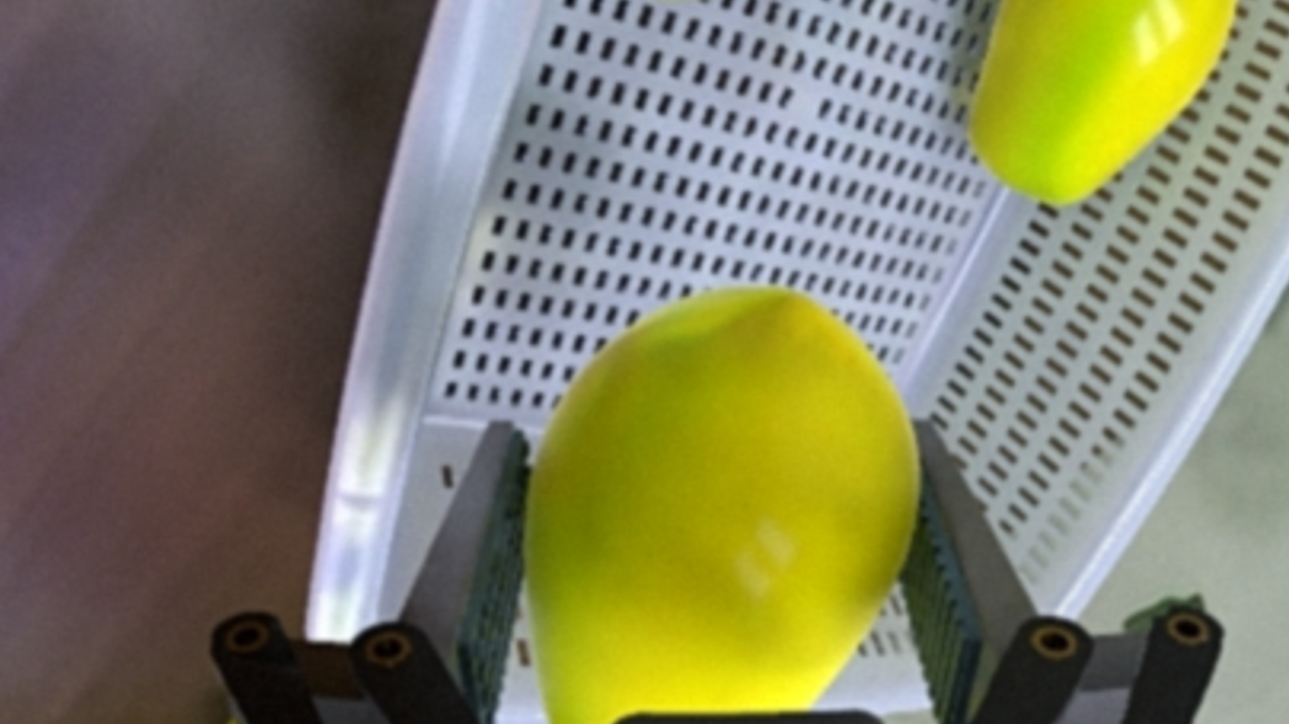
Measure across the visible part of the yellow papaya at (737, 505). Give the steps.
Actual span ≈ 6.9 cm
Opposite edges: (523, 571), (918, 450)
Span in the image = sqrt((918 - 523)^2 + (571 - 450)^2) = 413 px
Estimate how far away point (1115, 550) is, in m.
0.32
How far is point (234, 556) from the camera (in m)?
0.33
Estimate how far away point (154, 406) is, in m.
0.29
